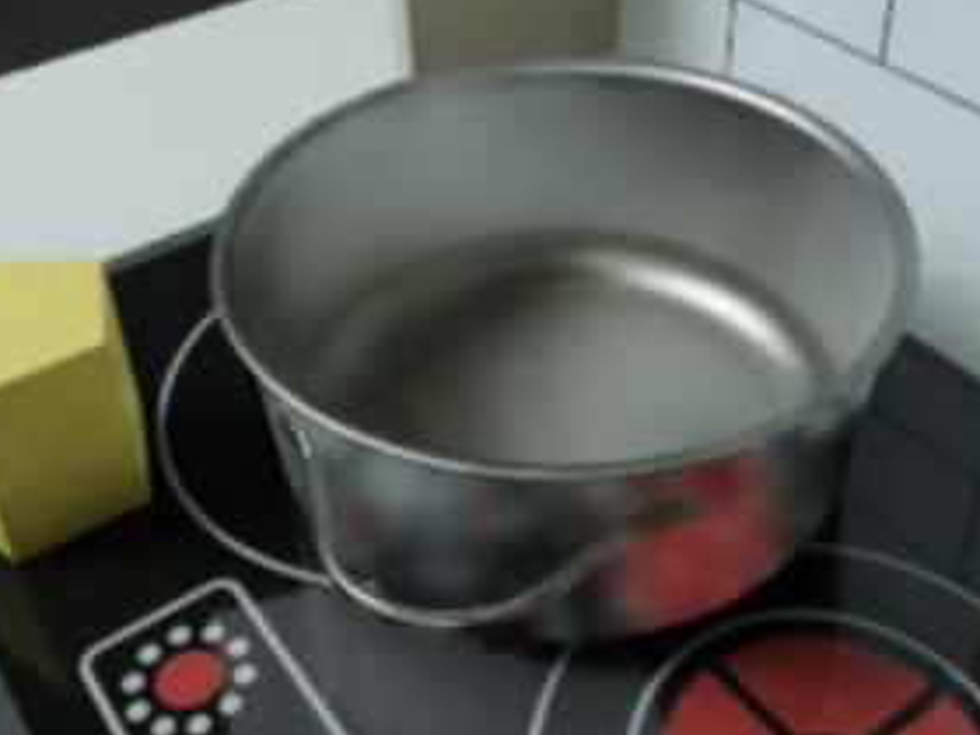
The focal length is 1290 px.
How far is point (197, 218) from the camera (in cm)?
32.6
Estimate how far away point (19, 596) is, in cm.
22.7
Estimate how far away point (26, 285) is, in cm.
23.5
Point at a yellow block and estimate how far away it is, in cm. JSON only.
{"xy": [36, 407], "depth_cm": 21.9}
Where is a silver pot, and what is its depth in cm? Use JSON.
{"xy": [540, 341], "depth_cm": 27.7}
